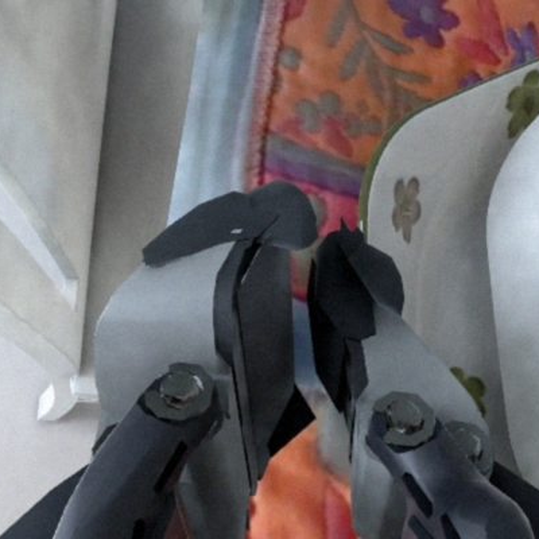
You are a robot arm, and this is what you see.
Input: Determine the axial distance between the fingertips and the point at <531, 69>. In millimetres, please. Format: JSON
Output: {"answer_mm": 87}
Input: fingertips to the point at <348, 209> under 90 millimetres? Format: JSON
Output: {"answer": true}
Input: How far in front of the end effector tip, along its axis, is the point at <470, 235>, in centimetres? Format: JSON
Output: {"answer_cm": 5.6}
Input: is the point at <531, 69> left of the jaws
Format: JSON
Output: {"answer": false}
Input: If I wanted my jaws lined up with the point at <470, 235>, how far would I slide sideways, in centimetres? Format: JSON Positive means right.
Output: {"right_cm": 5.4}
